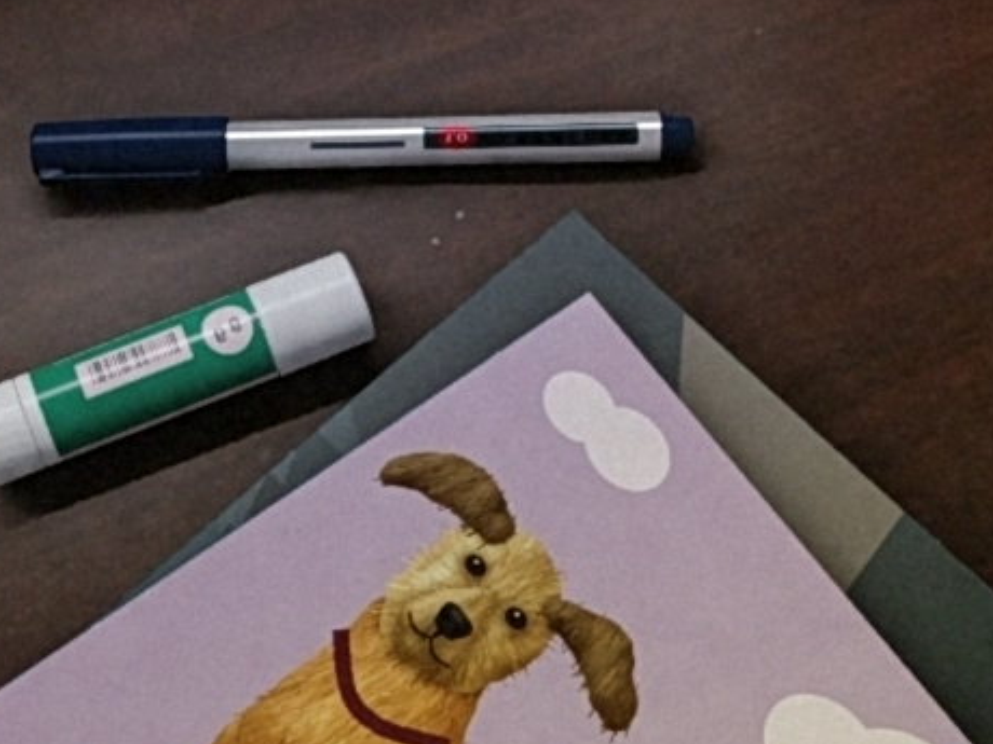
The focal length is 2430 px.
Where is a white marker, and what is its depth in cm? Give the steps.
Pixel: (517, 141)
Endpoints: (226, 145), (694, 135)
Span in the image = √((694 − 226)² + (145 − 135)²) = 468 px
Real span ≈ 10.0 cm
Depth = focal length × real span / span in the image = 2430 × 10.0 / 468 = 51.9 cm
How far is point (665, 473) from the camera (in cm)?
45.2
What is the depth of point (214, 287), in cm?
51.5
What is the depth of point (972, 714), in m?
0.437
